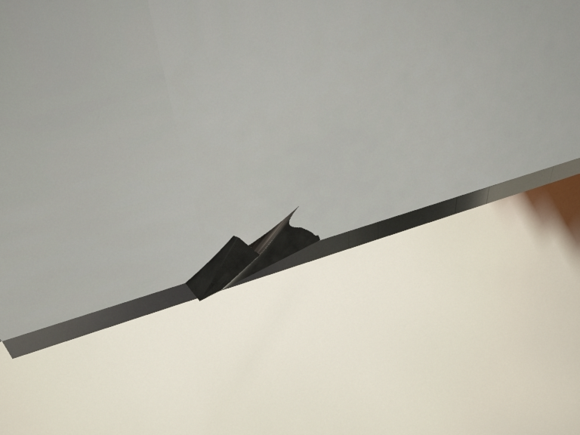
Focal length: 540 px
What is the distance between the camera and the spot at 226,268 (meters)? 2.05 metres
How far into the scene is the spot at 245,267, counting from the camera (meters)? 2.07 metres
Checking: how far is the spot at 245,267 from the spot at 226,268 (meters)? 0.07 metres
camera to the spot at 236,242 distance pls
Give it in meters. 2.06 metres
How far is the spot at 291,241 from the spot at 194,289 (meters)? 0.43 metres
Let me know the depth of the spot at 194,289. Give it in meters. 2.09 metres
